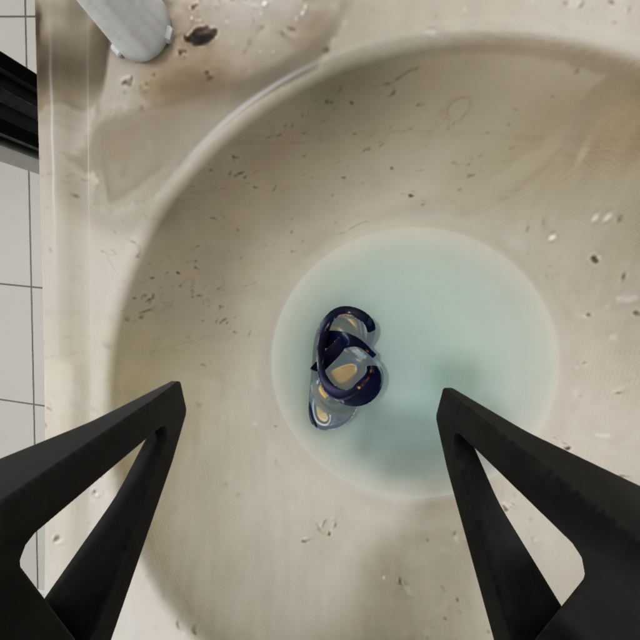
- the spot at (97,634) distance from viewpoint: 7 centimeters
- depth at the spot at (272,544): 31 centimeters
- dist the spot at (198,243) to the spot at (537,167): 26 centimeters
